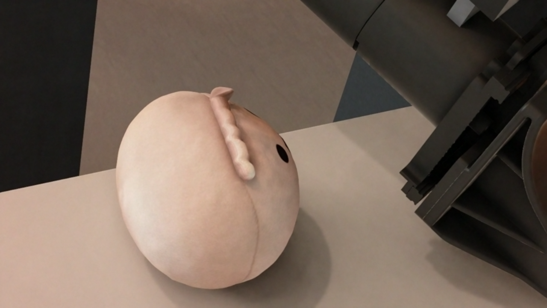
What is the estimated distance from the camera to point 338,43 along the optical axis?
182.0cm

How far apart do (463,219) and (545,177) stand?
0.191 ft

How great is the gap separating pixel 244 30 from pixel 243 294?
126.4 centimetres

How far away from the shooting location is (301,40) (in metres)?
1.808

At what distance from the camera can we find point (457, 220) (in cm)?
56.6

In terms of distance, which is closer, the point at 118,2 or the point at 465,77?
the point at 465,77

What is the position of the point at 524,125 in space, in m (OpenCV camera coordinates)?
(0.107, -0.012, 0.512)

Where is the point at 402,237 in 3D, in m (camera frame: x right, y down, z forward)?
(0.065, 0.042, 0.602)

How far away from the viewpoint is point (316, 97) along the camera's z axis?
173.5 cm

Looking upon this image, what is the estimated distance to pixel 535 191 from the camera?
51.7 cm

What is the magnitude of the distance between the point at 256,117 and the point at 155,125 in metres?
0.049

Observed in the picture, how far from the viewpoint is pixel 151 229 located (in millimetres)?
514

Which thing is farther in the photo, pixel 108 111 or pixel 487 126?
pixel 108 111

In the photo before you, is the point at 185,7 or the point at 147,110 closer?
the point at 147,110

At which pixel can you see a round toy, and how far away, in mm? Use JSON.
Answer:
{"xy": [220, 223], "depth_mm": 506}

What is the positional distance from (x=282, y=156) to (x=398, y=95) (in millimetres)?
701

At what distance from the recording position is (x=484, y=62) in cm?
52.6

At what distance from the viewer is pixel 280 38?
5.915 feet
